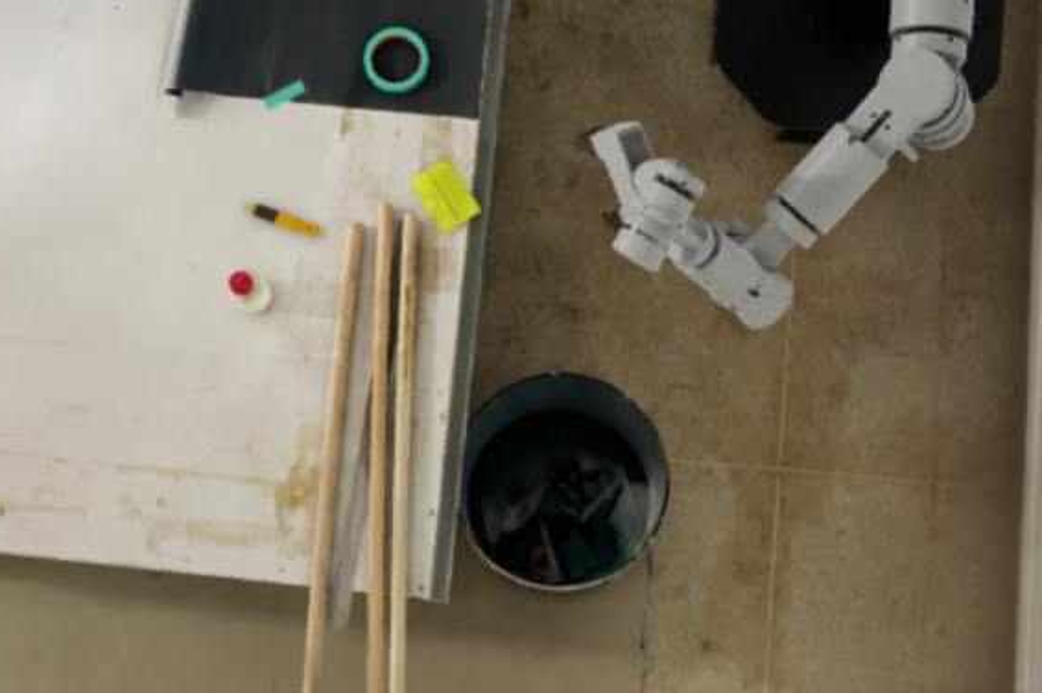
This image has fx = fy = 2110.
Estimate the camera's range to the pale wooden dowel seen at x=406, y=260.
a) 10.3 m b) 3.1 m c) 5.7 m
b
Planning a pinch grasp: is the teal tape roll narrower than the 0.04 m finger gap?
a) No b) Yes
a
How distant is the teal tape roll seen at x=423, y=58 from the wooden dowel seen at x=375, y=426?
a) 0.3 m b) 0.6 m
b
